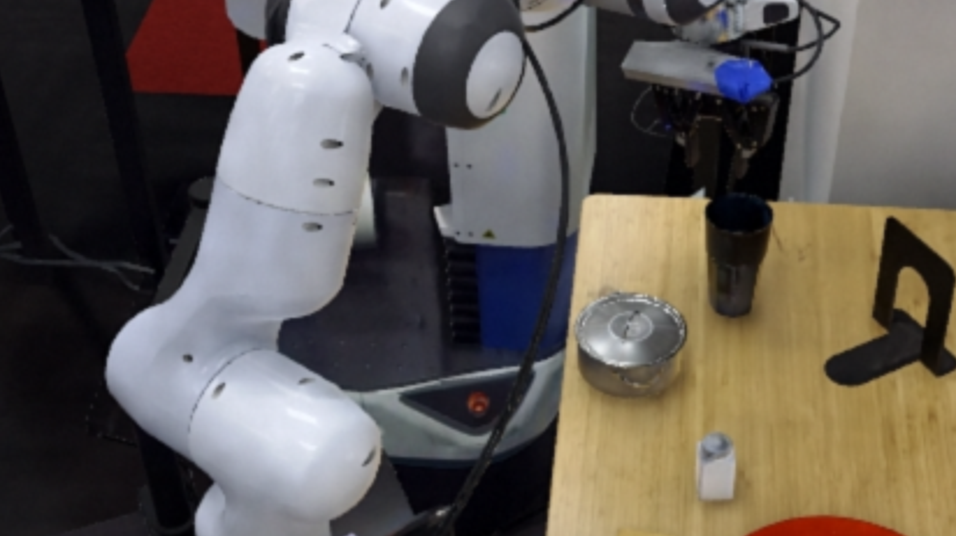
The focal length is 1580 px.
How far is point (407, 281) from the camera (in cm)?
260.1
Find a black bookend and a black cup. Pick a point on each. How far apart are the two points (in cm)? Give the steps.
Black bookend: pixel (931, 349), depth ≈ 174.1 cm
Black cup: pixel (736, 274), depth ≈ 177.1 cm
Gap across the image ≈ 22.8 cm
Depth gap = 177.1 - 174.1 = 3.0 cm
Total distance = √(gap across the image² + depth gap²) = √(22.8² + 3.0²) = 23.0 cm
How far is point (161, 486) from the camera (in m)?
1.609
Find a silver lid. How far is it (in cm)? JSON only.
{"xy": [629, 344], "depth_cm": 169.6}
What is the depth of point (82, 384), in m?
2.899
